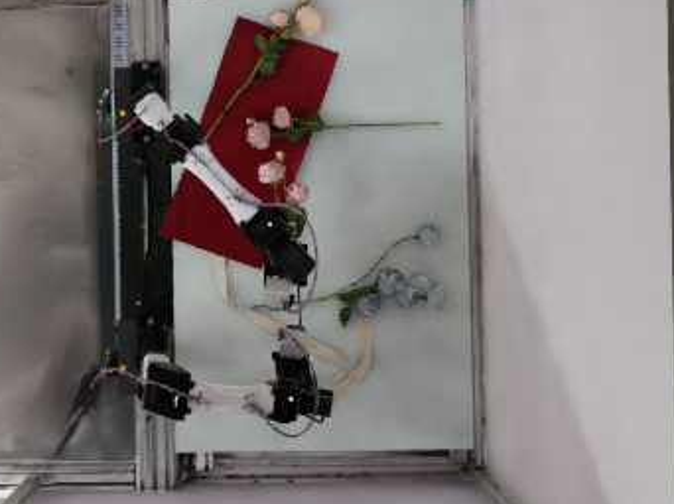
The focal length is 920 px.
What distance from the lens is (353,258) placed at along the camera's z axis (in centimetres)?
223.2

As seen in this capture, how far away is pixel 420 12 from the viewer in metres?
2.233

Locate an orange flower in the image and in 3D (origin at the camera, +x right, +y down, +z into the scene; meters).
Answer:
(306,20), at (-0.071, -0.544, 2.154)

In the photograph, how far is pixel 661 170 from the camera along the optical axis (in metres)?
1.276

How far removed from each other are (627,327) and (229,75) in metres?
1.168

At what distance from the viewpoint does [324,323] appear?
222.9cm

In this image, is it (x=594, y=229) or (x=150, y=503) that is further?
(x=150, y=503)

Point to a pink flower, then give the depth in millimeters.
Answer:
(316, 125), 2185 millimeters

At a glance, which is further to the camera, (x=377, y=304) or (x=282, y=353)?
(x=377, y=304)

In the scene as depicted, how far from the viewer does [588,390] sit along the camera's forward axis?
156.5 centimetres

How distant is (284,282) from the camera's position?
194.8cm

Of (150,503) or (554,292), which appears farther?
(150,503)

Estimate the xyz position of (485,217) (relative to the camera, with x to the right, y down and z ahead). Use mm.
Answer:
(345, -82, 2224)

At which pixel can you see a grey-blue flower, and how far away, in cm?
[395,288], 217.6 cm

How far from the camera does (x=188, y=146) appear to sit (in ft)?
6.038

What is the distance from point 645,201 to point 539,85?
1.707 feet

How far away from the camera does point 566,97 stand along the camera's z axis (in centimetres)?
163.5

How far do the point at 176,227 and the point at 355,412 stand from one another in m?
0.615

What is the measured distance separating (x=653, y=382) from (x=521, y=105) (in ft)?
2.469

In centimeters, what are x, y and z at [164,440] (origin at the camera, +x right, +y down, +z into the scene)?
(-41.3, 45.1, 219.8)
